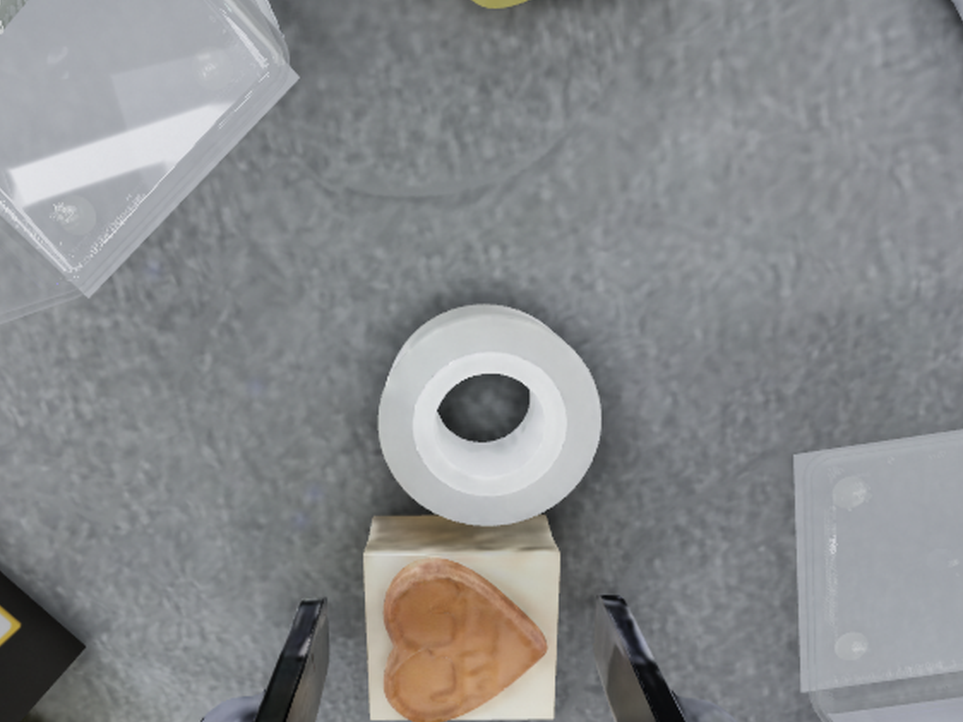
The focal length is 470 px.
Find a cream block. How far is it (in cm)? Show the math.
Pixel: (494, 652)
Opposite edges: (366, 621), (556, 619)
Size in pixels = √((556 − 366)² + (621 − 619)²) = 190 px
Physical size ≈ 5.0 cm
Distance from the camera = focal length × physical size ÷ size in pixels = 470 × 5.0 ÷ 190 = 12.4 cm
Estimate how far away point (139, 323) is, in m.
0.13
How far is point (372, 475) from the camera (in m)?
0.14
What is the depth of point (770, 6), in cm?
11.6
